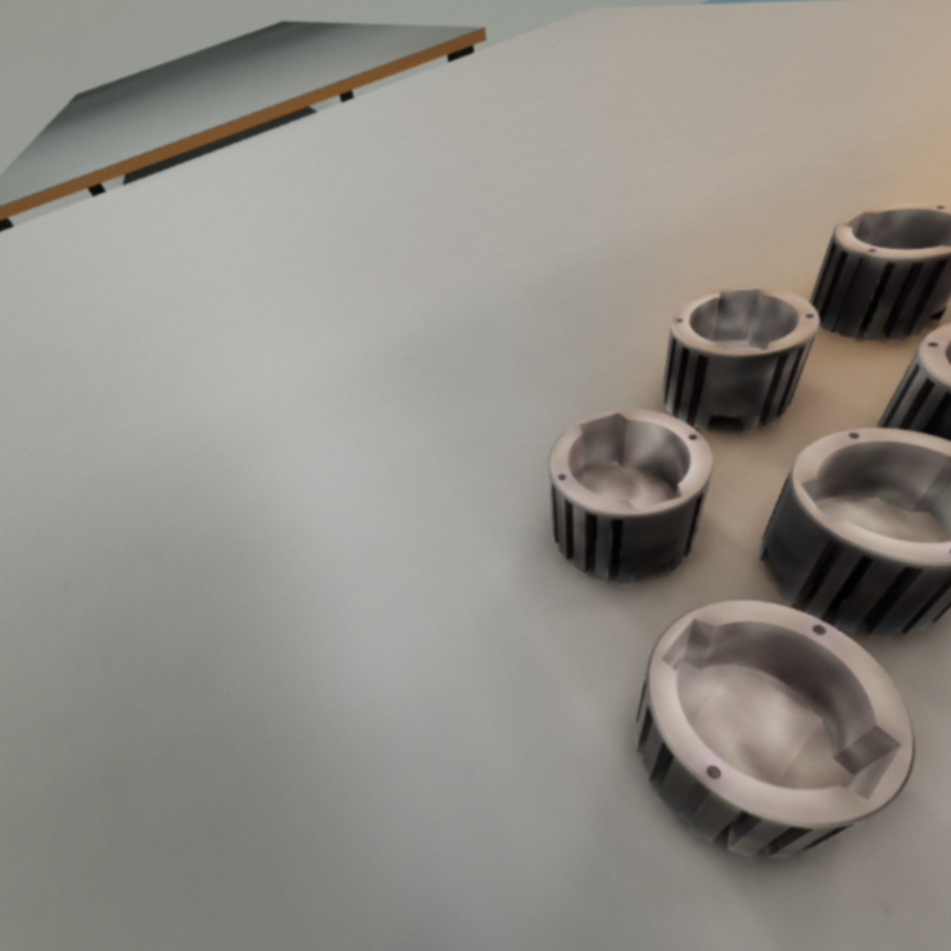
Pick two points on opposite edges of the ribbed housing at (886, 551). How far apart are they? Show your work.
Actual span: about 6.1 cm
Opposite edges: (853, 632), (934, 436)
Span in pixels = sqrt((934 - 853)^2 + (632 - 436)^2) = 212 px
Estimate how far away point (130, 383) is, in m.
0.374
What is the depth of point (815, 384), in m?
0.225
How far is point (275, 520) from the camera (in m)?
0.246
